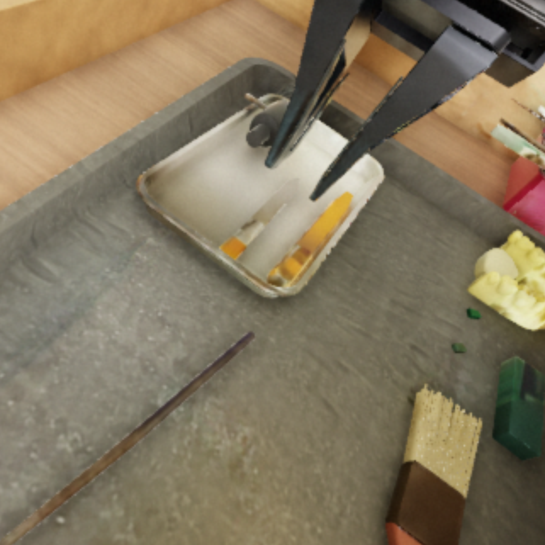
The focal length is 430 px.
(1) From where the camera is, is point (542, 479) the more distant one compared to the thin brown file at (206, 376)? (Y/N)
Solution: Y
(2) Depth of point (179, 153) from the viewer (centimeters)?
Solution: 22.6
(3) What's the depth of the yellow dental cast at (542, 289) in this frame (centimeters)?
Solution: 30.3
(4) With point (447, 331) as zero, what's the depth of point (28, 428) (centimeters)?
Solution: -12.7
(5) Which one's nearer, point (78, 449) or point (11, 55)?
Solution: point (78, 449)
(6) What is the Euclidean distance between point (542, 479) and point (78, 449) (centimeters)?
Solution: 20.7
